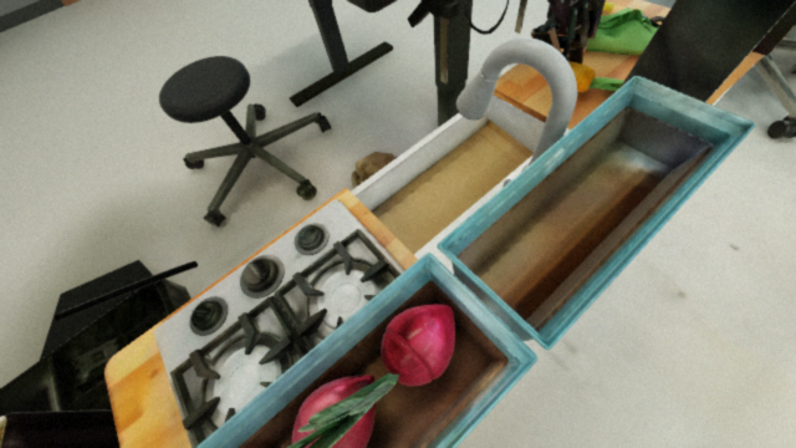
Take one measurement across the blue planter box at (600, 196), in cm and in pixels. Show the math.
Real span: about 10.2 cm
Endpoints: (548, 148), (649, 241)
Span in pixels = sqrt((649 - 548)^2 + (241 - 148)^2) = 137 px
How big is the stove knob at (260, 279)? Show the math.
Real span: about 4.4 cm
Endpoints: (260, 258), (260, 292)
Span in pixels = 292 - 258 = 34 px
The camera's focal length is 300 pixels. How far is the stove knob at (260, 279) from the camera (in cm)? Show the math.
Distance from the camera = focal length * real span / span in pixels = 300 * 4.4 / 34 = 38.8 cm
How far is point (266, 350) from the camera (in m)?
0.352
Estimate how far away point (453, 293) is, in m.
0.221
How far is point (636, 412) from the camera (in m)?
0.744
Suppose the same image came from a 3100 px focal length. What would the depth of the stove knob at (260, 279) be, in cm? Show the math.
Distance from the camera = focal length * real span / span in pixels = 3100 * 4.4 / 34 = 401.2 cm
